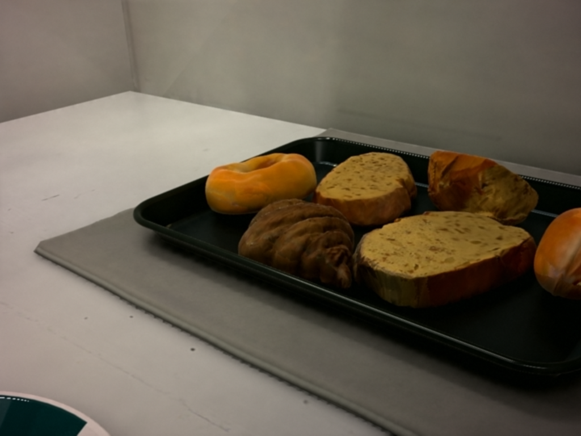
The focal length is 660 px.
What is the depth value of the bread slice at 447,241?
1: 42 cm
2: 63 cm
1
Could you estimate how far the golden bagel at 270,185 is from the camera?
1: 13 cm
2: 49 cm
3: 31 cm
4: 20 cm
2
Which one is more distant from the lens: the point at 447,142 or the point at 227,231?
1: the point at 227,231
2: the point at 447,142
2
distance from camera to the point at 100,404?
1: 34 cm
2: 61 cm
1
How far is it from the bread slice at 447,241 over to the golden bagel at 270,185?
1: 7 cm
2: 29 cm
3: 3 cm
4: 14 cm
4
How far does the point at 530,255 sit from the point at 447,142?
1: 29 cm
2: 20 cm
1
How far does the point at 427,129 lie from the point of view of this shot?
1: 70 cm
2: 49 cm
1
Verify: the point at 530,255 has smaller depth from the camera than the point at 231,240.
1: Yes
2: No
1
